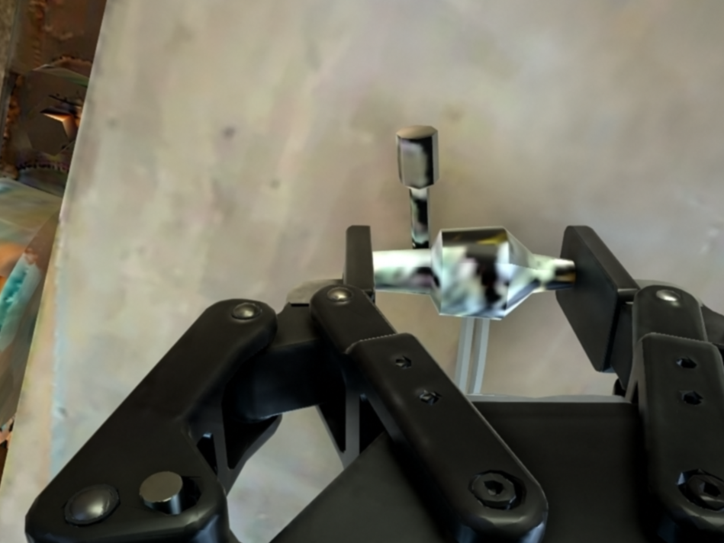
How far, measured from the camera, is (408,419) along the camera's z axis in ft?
0.285

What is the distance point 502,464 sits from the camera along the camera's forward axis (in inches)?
3.13

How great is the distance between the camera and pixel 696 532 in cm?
7.2

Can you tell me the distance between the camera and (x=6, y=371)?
0.862 feet

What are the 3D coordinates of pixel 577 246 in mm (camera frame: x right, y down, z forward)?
(53, -6, 158)

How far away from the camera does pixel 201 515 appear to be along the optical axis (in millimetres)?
78

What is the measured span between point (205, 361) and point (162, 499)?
0.030m

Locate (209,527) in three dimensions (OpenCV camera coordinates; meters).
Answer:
(-0.019, 0.031, 0.078)

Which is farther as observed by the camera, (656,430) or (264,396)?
(264,396)

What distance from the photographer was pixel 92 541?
74mm

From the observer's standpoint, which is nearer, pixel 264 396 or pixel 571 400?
pixel 571 400

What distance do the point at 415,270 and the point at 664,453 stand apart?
8.5 cm

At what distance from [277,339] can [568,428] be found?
5.4 centimetres

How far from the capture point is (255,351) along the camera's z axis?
0.115m

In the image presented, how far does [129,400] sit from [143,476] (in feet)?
0.055

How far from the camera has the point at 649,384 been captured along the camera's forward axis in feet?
0.311

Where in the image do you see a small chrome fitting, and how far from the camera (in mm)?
(481, 256), 153 mm

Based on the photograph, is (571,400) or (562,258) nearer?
(571,400)
